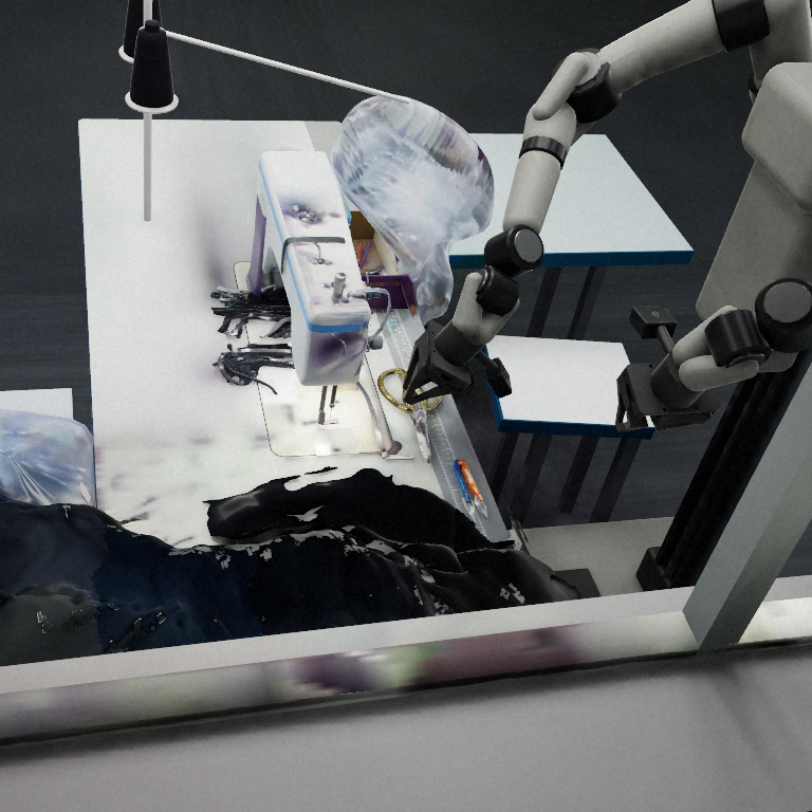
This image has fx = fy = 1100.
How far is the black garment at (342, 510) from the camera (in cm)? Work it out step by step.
Physical size ≈ 28.8 cm
Endpoints: (240, 494), (454, 528)
Size in pixels = √((454 − 240)² + (528 − 494)²) = 217 px
Depth = focal length × physical size / size in pixels = 1100 × 28.8 / 217 = 146.0 cm
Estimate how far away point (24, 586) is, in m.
1.158
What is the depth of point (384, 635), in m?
1.007
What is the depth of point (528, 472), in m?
2.221
